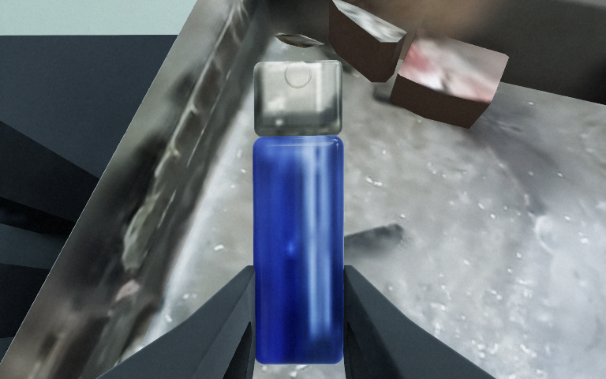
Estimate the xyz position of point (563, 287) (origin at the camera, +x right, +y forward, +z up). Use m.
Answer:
(0.132, 0.165, -0.049)

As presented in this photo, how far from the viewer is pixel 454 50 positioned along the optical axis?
18.1 cm

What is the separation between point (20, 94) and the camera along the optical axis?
1.379ft

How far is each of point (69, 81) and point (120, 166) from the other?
39.1 centimetres

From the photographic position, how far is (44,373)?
115 millimetres

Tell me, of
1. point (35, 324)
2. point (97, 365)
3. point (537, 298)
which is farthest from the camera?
point (537, 298)

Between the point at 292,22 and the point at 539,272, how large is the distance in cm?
20.8

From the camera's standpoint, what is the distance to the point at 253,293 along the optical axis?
0.270ft

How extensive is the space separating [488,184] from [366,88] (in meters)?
0.092

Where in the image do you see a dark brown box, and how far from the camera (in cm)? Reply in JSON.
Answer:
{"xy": [459, 81], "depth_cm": 17.4}

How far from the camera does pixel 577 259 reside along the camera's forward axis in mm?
168

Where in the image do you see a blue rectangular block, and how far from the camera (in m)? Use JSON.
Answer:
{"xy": [303, 101], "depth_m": 0.082}

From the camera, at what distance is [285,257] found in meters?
0.083

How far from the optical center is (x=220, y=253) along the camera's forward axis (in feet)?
0.593

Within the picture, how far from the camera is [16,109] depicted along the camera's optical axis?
41.3cm

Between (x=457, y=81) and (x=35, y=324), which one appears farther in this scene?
(x=457, y=81)

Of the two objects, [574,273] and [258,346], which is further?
[574,273]

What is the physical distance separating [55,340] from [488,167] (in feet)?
0.718

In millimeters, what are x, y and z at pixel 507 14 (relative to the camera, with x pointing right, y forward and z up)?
(104, 165, 89)
